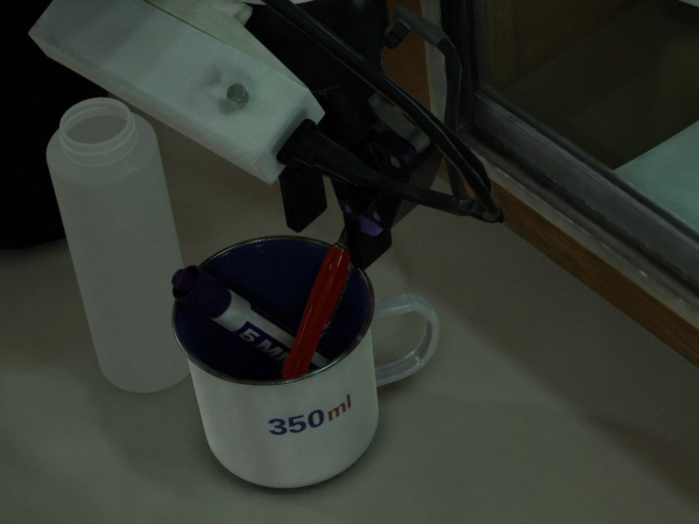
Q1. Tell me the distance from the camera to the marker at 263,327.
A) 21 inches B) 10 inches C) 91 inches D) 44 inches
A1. D

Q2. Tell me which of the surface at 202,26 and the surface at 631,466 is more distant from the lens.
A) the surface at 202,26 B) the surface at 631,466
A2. B

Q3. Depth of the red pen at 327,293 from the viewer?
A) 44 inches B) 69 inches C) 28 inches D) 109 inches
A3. A

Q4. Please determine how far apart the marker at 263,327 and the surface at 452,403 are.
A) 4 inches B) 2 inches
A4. A

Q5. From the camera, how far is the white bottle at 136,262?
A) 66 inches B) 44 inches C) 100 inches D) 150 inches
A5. B

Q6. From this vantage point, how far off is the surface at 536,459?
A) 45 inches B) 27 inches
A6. A

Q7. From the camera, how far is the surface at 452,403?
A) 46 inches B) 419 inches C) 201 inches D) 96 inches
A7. A

